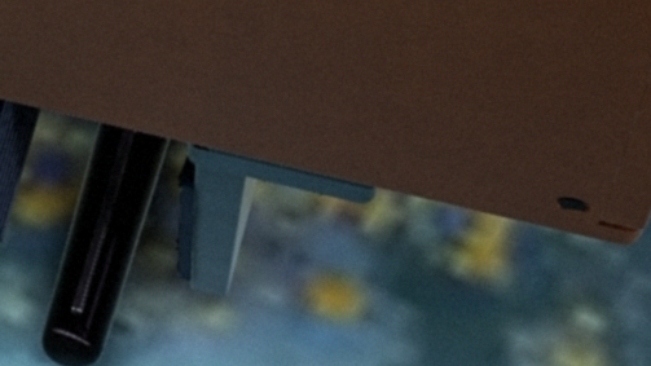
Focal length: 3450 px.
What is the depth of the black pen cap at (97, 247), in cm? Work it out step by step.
True size ≈ 1.1 cm
Opposite edges: (67, 239), (132, 257)
Apparent size = √((132 − 67)² + (257 − 239)²) = 67 px
Depth = focal length × true size ÷ apparent size = 3450 × 1.1 ÷ 67 = 56.6 cm
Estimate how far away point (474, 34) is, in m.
0.403
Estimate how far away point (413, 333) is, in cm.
55.3
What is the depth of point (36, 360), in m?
0.549
